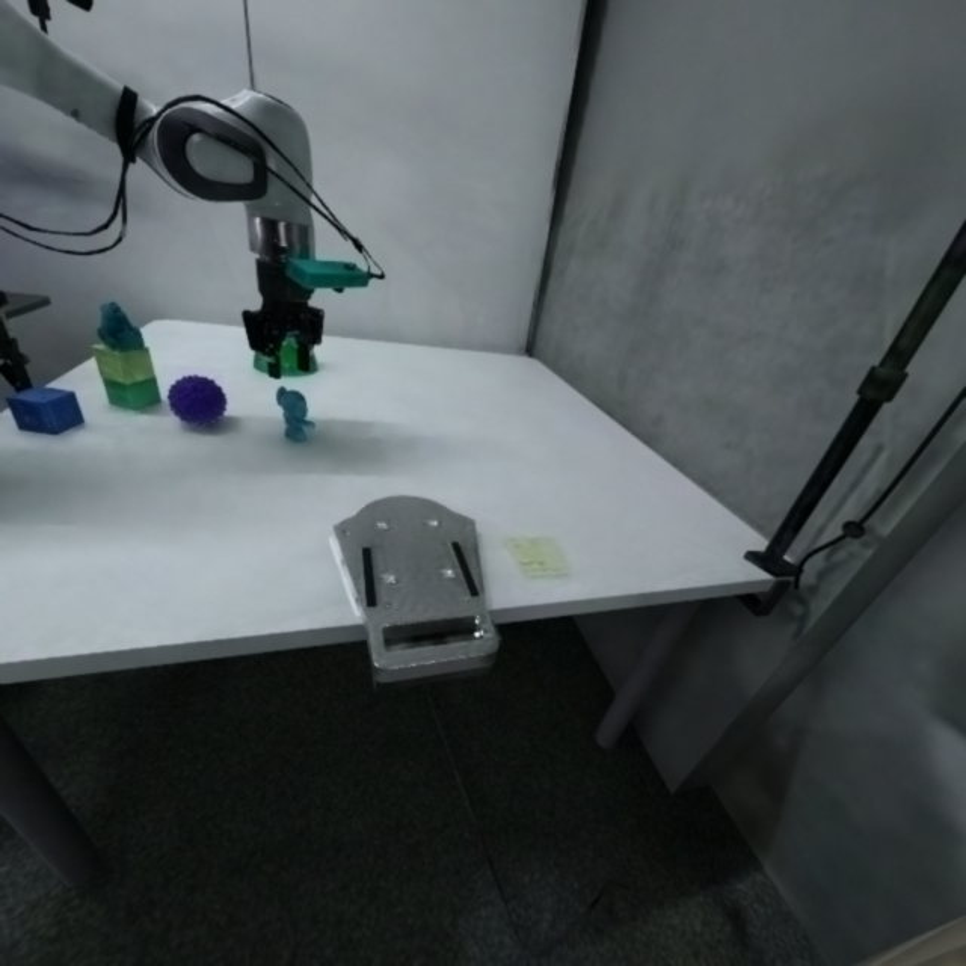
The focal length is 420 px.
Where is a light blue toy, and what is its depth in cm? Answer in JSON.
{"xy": [296, 405], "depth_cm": 71.2}
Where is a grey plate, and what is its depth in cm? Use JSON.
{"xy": [382, 559], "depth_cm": 49.8}
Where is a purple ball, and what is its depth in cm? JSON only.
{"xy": [196, 396], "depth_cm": 69.2}
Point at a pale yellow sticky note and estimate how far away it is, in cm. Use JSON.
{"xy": [541, 560], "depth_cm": 57.4}
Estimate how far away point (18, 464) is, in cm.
56.7
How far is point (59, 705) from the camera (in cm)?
89.1
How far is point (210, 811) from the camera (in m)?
0.78
